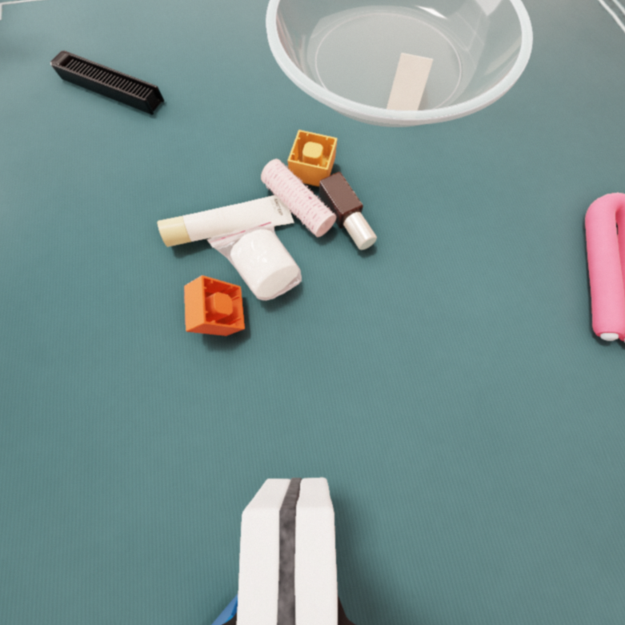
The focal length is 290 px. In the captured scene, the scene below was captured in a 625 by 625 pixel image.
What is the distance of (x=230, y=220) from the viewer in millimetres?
217

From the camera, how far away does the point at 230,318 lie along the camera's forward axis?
205 mm

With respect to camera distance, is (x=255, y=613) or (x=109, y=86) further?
(x=109, y=86)

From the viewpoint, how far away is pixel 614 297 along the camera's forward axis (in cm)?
20.2

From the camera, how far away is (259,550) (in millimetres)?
75

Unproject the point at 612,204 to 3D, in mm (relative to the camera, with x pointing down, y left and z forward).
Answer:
(-84, -231, 224)

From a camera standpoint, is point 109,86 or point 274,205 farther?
point 109,86

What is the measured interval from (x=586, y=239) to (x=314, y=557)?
0.292 metres

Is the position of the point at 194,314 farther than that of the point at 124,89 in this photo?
No

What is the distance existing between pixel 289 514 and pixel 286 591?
0.055ft

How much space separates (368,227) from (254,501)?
186 mm

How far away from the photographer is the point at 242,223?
0.220m

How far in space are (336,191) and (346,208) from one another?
1.6 cm

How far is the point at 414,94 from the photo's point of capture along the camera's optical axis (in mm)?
255

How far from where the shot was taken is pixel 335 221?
232mm

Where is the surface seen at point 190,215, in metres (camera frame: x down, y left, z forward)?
(-0.072, 0.090, 0.212)

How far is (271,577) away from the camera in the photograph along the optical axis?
0.073 m
